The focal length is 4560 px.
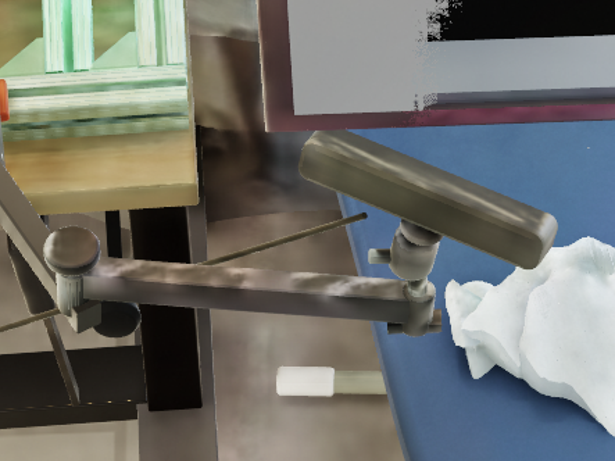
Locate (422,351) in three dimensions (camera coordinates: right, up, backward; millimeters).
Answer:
(84, -89, -3320)

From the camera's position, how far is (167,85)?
3.588 meters

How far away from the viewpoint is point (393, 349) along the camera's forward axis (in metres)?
3.325

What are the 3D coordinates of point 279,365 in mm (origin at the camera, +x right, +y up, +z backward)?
(-27, -132, -4436)

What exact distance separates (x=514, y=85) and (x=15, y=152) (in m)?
0.908

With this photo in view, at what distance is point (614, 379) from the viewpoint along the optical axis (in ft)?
10.734

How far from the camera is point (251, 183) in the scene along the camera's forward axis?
4518mm

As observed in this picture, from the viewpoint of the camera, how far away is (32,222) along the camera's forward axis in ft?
10.225

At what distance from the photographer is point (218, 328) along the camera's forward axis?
446.7 centimetres

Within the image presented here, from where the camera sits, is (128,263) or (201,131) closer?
(128,263)

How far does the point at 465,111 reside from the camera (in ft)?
9.108

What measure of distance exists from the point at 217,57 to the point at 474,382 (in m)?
1.151

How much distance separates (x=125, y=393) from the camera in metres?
4.235

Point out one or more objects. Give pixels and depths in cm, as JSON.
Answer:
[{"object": "white cloth", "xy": [579, 290], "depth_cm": 328.0}]

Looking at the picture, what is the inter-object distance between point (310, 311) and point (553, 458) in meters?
0.279

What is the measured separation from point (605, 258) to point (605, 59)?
575 millimetres
